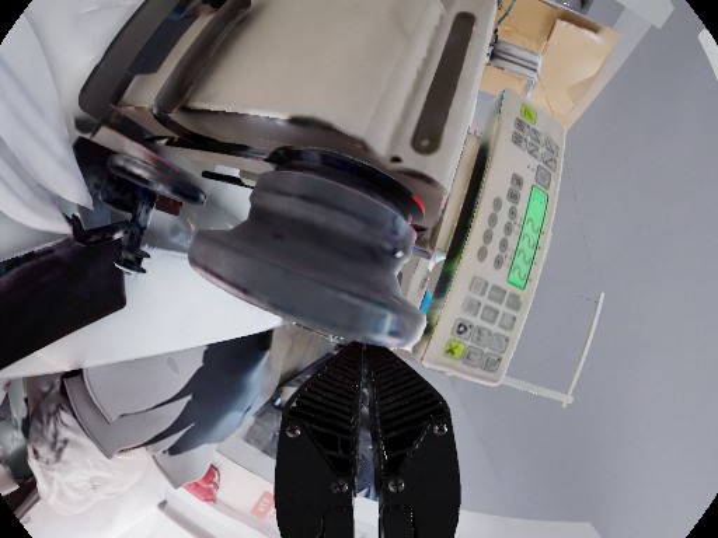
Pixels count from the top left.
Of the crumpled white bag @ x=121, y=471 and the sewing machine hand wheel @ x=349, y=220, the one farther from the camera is the crumpled white bag.
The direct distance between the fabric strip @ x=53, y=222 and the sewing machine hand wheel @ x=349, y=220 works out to 184 mm.
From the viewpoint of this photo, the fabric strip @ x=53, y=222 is 106 mm away.
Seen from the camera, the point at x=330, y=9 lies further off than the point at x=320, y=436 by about 25 mm.
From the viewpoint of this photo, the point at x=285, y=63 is 113 mm away.
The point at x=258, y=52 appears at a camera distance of 117 mm.
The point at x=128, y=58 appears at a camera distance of 124 mm.
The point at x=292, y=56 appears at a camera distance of 113 mm.
